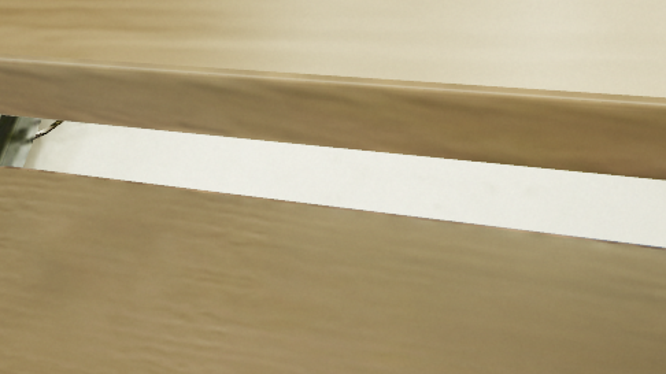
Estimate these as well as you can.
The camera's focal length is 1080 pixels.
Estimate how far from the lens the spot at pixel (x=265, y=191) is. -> around 121.3 cm
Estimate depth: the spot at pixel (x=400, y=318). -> around 26.3 cm
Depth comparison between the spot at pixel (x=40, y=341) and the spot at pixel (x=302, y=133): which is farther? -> the spot at pixel (x=40, y=341)
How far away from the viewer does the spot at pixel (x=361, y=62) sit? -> around 13.6 cm
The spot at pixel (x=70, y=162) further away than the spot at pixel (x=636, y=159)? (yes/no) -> yes
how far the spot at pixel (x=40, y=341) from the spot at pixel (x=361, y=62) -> around 19.0 cm
